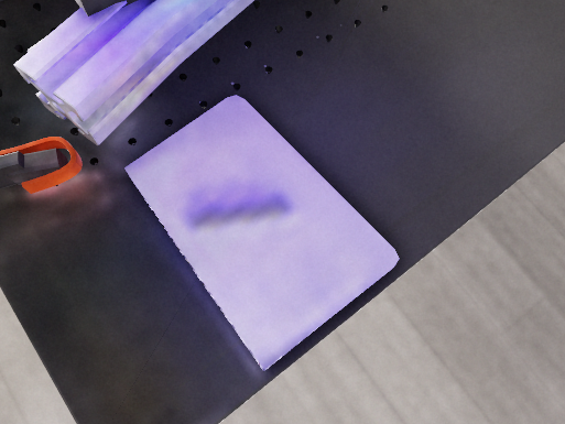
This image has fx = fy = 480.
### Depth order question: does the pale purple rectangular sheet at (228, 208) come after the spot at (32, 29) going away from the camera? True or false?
False.

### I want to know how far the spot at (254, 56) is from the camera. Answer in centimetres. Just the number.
35.7

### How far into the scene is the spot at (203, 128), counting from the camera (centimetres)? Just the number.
32.1

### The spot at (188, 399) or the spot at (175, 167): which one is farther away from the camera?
spot at (175, 167)

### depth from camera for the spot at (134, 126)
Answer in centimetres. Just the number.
33.4

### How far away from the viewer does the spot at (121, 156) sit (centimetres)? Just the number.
32.5

